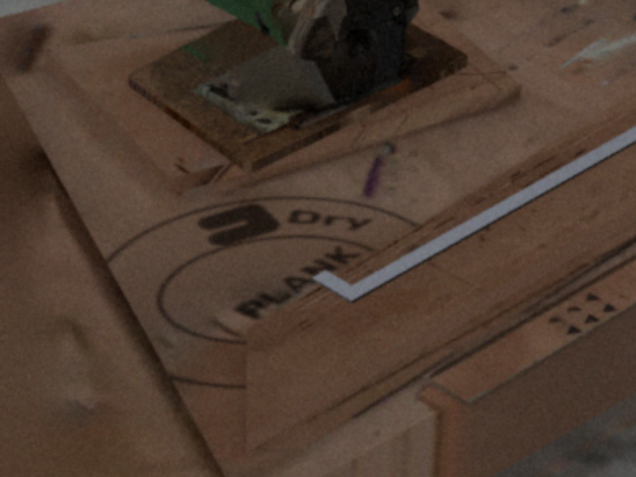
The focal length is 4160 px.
Roughly how far is the plywood board at (156, 131) from the spot at (249, 441) in the actual scene? Reply in plain English. Straight-line distance, the plywood board at (156, 131) to the spot at (249, 441): 1.5ft.
Give me the range from the camera to the spot at (169, 142). Use a full sentence. The depth at the spot at (169, 142) is 12.5ft.
Does the green electric saw at (340, 35) sit beyond the 20ft mark from the camera? No.
